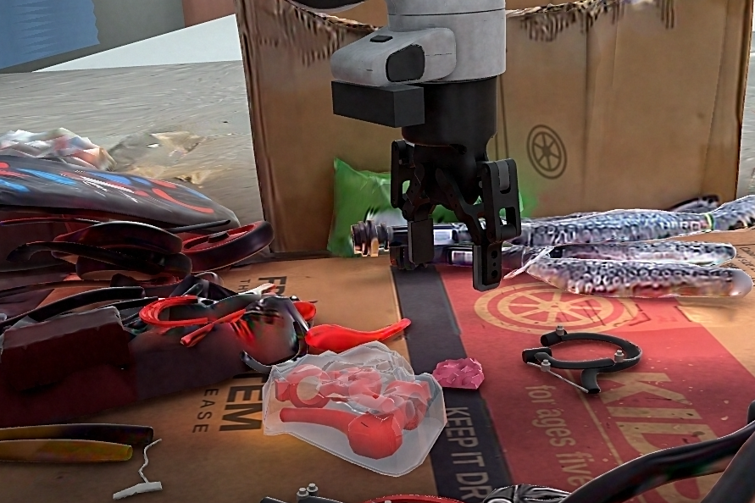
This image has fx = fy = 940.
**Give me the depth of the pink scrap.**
It's roughly 32.5 inches from the lens.

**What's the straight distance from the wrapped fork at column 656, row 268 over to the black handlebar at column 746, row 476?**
About 19.6 inches, straight-line.

